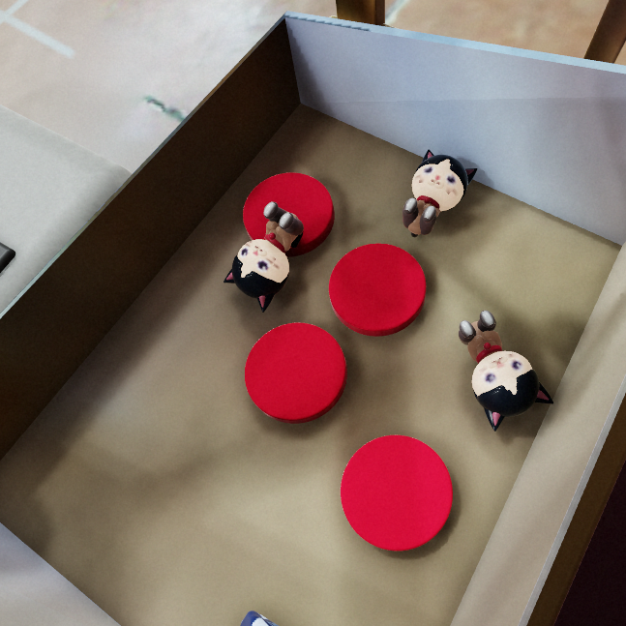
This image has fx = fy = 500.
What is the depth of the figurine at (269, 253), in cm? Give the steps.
Physical span ≈ 4.2 cm
Endpoints: (245, 294), (294, 214)
Span in the image = √((294 - 245)² + (294 - 214)²) = 94 px
Depth = focal length × physical span / span in the image = 500 × 4.2 / 94 = 22.3 cm
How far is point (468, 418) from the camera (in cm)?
21.5
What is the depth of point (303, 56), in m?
0.250
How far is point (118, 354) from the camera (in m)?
0.235
